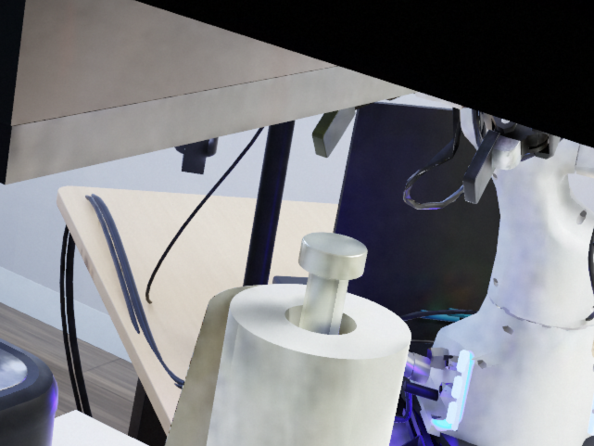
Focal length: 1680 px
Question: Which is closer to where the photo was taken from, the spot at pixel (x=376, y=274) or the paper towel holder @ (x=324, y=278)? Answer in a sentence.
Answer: The paper towel holder @ (x=324, y=278) is the nearer one.

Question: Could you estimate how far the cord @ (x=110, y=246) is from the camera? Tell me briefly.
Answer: 2.04 meters or so.

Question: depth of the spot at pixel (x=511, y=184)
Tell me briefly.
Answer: Around 1.56 meters.

